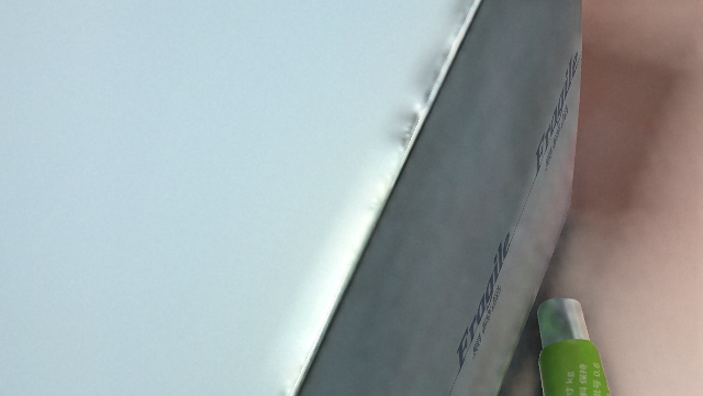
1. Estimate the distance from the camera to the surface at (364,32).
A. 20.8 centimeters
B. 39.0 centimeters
B.
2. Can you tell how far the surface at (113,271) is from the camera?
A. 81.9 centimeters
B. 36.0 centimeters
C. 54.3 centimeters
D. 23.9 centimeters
B.
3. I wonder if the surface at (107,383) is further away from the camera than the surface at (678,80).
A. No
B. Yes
A.
